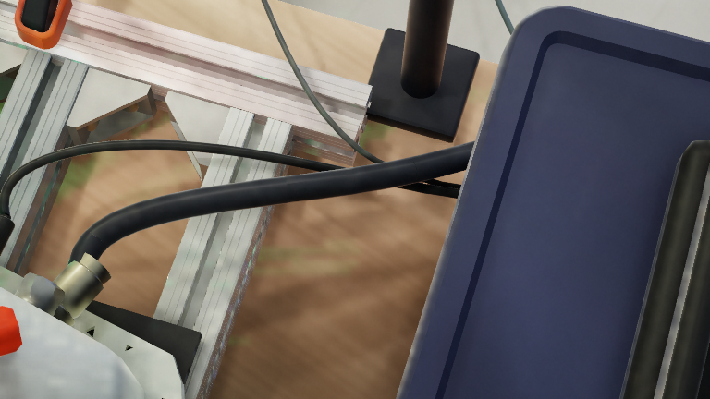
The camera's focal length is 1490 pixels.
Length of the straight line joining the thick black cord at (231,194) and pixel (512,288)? 8 inches
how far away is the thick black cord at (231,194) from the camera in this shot 32 inches
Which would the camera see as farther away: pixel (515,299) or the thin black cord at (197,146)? The thin black cord at (197,146)
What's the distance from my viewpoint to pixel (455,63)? 35 inches
